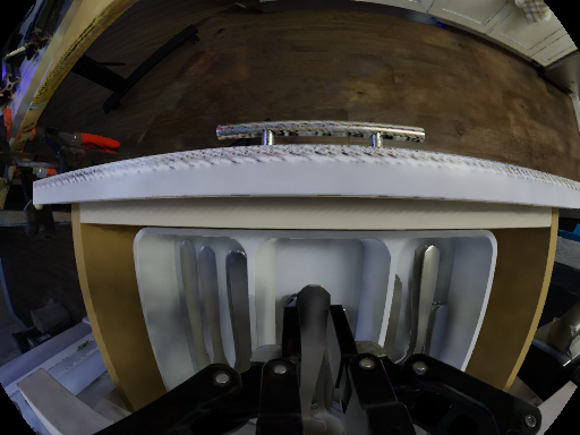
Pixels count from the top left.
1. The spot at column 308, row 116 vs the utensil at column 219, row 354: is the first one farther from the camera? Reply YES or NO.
YES
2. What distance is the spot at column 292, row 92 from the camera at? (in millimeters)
I'd say 899 mm.
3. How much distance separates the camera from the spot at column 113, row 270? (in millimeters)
It's roughly 155 mm from the lens.
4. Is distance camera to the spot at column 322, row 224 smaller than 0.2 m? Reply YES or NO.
YES
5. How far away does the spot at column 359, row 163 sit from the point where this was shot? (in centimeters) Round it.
It's about 8 cm away.
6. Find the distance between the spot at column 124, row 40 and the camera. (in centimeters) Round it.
Depth: 95 cm.
